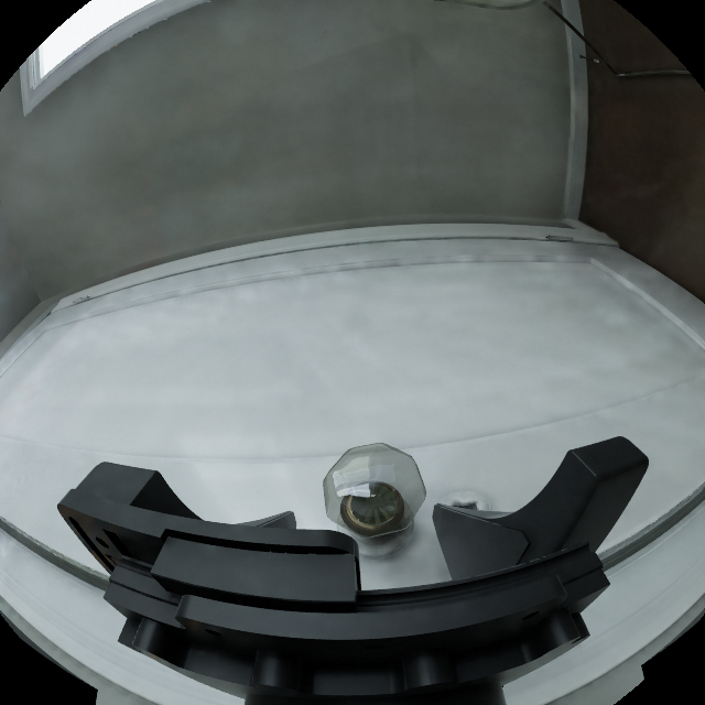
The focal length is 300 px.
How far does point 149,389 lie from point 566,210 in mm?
1324

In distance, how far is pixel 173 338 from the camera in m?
0.454

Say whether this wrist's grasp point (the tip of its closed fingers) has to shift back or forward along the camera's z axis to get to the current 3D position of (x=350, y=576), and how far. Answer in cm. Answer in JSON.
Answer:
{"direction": "back", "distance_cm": 11.3}

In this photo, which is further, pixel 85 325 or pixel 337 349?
pixel 85 325

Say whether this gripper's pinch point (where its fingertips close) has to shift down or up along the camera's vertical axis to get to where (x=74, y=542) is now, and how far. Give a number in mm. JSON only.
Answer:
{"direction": "down", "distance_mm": 83}

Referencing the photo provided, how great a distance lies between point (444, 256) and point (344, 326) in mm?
318

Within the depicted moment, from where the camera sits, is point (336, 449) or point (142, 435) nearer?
point (336, 449)

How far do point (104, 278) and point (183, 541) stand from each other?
136.0 centimetres

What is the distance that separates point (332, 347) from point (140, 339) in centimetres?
37.9

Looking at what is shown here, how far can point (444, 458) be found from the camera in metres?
0.218

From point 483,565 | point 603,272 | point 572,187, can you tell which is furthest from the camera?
point 572,187

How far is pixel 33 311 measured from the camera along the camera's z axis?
0.871 metres

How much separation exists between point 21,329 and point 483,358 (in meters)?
1.613

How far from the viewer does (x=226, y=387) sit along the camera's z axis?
0.337m

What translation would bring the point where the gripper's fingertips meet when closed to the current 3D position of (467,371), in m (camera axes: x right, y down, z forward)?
(0.122, -0.065, 0.175)

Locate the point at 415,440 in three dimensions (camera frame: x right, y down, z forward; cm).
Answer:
(5.5, 7.7, 25.3)

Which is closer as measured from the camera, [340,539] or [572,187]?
[340,539]

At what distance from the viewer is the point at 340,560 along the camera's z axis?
3.4 centimetres

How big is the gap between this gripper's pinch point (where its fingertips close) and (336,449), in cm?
11.1

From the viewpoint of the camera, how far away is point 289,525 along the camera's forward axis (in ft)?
0.426

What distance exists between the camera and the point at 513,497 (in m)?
0.180

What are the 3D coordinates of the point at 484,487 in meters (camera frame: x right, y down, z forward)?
(0.096, 0.099, 0.192)

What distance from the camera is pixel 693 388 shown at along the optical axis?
0.209m

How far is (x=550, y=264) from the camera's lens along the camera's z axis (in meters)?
0.575

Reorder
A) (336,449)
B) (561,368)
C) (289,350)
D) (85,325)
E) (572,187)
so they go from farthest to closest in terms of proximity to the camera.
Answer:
(572,187), (85,325), (289,350), (561,368), (336,449)

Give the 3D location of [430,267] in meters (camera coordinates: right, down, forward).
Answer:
(0.158, -0.173, 0.584)

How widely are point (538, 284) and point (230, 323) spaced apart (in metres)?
0.561
